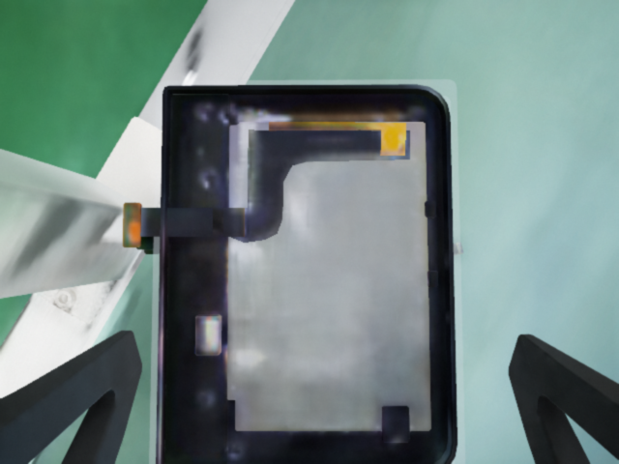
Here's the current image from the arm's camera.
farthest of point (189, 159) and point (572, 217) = Point (572, 217)
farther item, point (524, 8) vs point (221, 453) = Point (524, 8)
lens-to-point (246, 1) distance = 27.3 cm
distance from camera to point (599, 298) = 26.1 cm
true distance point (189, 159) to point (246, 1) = 18.8 cm
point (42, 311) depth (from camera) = 26.3 cm
